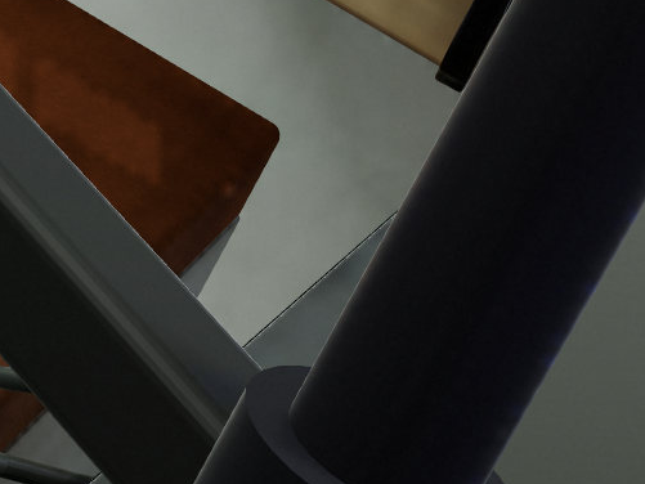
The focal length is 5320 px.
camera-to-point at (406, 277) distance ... 69.5 cm.
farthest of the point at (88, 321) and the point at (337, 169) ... The point at (337, 169).
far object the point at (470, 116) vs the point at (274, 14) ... The point at (274, 14).
